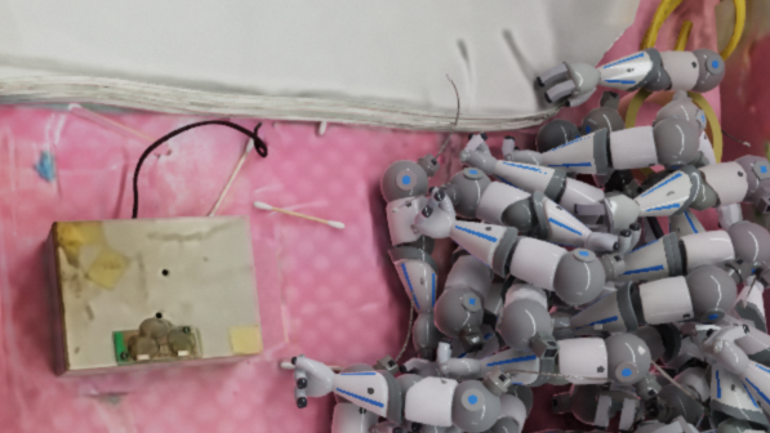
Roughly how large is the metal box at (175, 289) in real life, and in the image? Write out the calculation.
Physical size ≈ 12.7 cm
Opposite edges: (51, 300), (256, 282)
Size in pixels = sqrt((256 - 51)^2 + (300 - 282)^2) = 206 px
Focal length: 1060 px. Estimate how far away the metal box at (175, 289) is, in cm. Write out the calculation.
Depth = focal length * physical size / size in pixels = 1060 * 12.7 / 206 = 65.3 cm
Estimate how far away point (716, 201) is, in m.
0.753
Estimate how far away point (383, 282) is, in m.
0.774
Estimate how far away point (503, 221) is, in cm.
75.7
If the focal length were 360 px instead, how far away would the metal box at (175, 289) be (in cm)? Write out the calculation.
Depth = focal length * physical size / size in pixels = 360 * 12.7 / 206 = 22.2 cm
